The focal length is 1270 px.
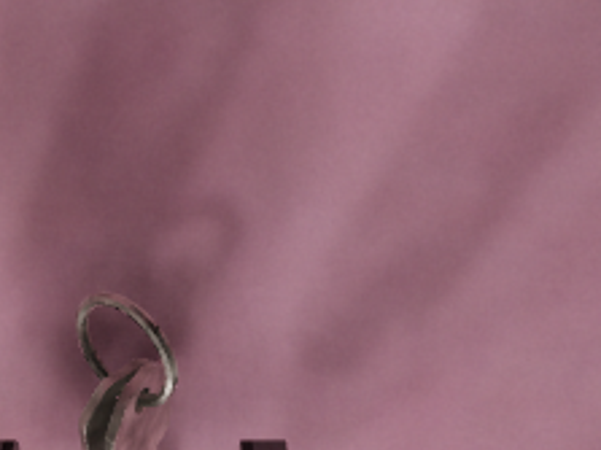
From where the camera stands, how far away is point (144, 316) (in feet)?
0.568

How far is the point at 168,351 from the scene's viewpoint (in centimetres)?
17.4

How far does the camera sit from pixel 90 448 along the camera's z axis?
18.5cm

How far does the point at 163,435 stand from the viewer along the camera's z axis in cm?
19.7

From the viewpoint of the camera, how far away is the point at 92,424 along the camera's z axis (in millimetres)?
182

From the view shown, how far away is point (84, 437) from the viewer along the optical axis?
7.20 inches

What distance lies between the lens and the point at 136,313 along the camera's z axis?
0.569 ft

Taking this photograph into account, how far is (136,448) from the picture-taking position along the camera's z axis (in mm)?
188

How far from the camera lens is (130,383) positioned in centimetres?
18.1
